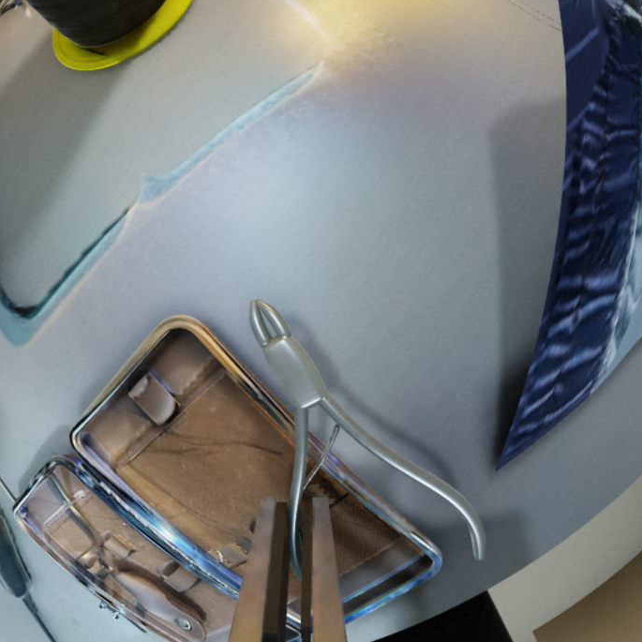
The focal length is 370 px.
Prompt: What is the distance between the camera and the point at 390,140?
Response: 119 mm

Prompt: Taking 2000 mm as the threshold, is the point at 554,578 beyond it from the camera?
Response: no

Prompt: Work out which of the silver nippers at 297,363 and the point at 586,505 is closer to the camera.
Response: the silver nippers at 297,363

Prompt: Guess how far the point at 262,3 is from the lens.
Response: 107 mm

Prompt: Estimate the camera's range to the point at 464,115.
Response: 118 mm

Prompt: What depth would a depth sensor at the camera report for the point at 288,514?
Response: 92 mm

